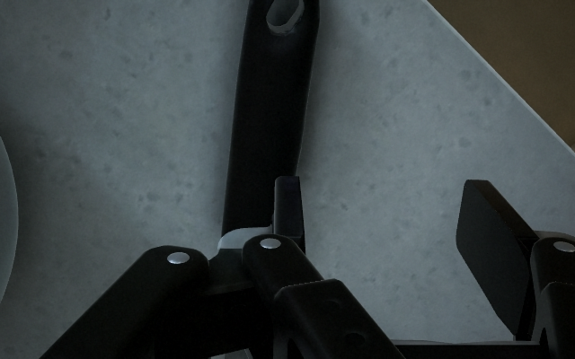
**Question:** hand lined up w/ pixel (172, 55) to within 4.4 centimeters?
**Answer:** Nope

**Question:** From this vantage point, how far off is pixel (172, 55)?
**Answer:** 21.9 centimeters

**Question:** Tell me the along-axis distance from the gripper's tips to pixel (27, 179).
**Answer:** 6.6 centimeters

